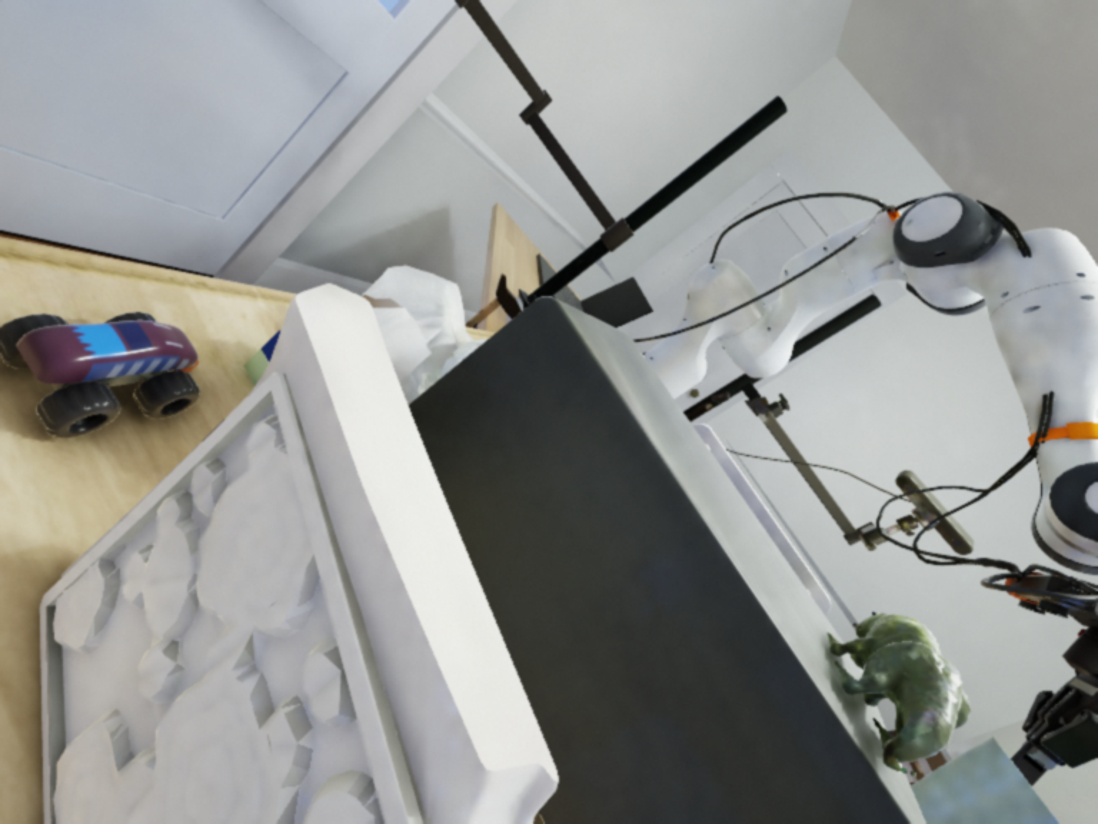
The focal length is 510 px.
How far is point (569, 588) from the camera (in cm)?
29.7
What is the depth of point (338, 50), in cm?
129.5
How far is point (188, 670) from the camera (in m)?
0.155
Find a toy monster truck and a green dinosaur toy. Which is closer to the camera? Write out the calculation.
Toy monster truck: pixel (77, 356), depth ≈ 22.8 cm
Green dinosaur toy: pixel (922, 681), depth ≈ 27.4 cm
Depths: 22.8 < 27.4
Answer: toy monster truck
